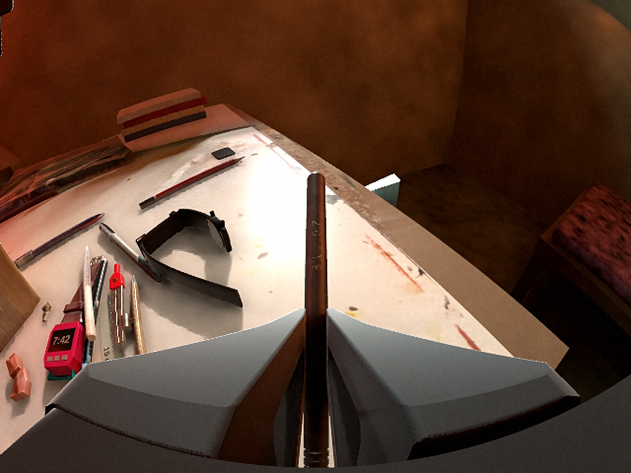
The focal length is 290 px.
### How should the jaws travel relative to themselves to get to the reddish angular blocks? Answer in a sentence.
23.2 centimeters left, 9.1 centimeters down and 0.8 centimeters forward to get there.

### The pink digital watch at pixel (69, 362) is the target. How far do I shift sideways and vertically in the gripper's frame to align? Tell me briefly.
Move the gripper 17.7 centimeters left and 6.8 centimeters down.

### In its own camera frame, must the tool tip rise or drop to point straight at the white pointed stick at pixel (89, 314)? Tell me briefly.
Down, in the image.

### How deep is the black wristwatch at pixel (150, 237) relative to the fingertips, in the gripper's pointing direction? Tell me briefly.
About 14.9 centimeters along the axis.

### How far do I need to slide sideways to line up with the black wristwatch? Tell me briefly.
Looks like 15.7 centimeters left.

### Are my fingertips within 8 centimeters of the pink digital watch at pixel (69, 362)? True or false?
false

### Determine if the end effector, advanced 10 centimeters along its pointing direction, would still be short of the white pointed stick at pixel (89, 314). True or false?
false

